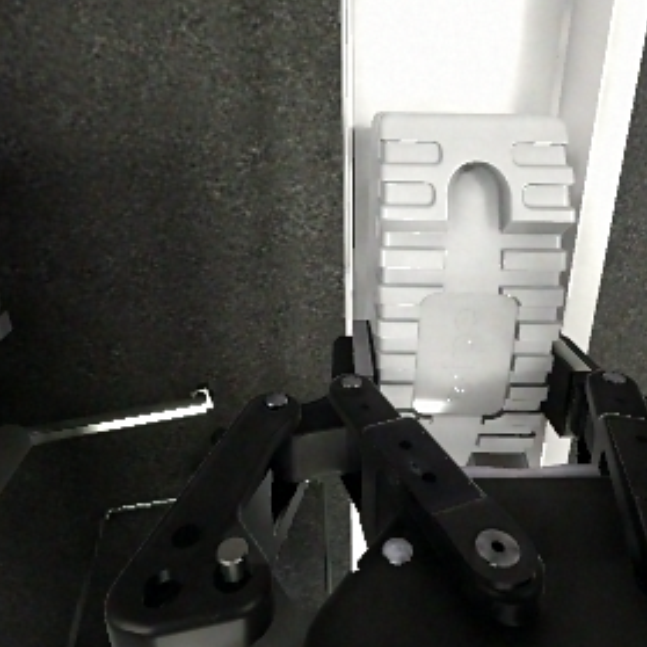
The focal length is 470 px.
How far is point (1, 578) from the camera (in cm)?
103.6
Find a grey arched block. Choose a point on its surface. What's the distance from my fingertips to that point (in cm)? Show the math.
Where the fingertips would meet: pixel (444, 343), depth ~ 16.8 cm
Grey arched block: pixel (471, 286), depth ~ 13.4 cm
Forward = object depth - fingertip depth = 13.4 - 16.8 = -3.4 cm
Right of the fingertips ~ 0.1 cm
Down from the fingertips ~ -2.1 cm
Straight-line distance = sqrt(forward**2 + right**2 + down**2) = sqrt((-3.4)**2 + 0.1**2 + (-2.1)**2) = 4.0 cm
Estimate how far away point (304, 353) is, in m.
0.974
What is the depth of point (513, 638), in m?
0.063
